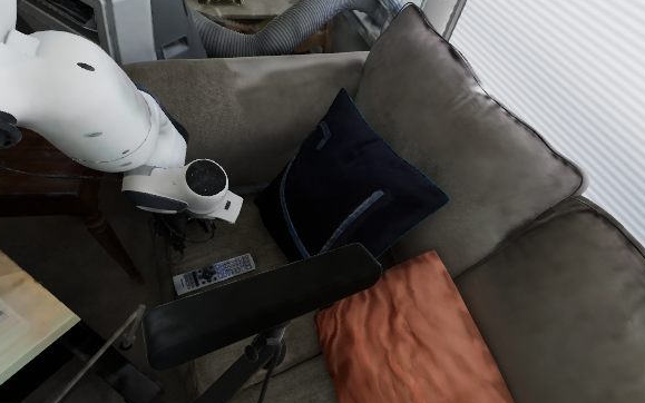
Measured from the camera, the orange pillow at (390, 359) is 67.0 centimeters away.
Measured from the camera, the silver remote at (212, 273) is 85.9 centimeters away.
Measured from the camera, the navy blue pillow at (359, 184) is 75.5 centimeters away.
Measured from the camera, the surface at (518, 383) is 61.2 centimeters away.
